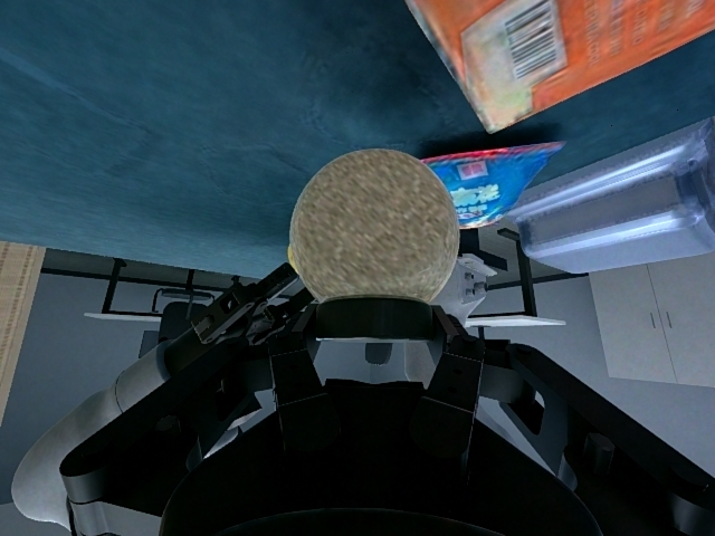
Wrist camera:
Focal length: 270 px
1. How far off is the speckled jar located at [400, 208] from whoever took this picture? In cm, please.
Around 12.6 cm.
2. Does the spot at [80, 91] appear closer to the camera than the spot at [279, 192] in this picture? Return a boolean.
true
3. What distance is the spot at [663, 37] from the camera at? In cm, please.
About 10.7 cm from the camera.
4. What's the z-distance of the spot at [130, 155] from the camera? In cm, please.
That's 27.1 cm.
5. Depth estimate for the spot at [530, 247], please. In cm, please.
Estimated at 45.8 cm.
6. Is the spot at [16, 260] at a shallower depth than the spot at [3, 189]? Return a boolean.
false
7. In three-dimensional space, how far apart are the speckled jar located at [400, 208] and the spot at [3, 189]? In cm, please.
Just about 51.8 cm.
